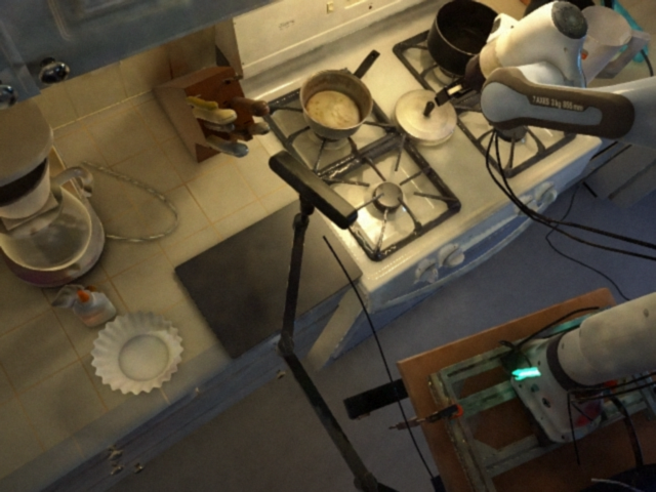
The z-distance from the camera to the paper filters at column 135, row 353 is 1.0 m.
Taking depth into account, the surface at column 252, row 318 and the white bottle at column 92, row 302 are 0.3 m apart.
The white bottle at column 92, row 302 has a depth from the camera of 0.9 m.
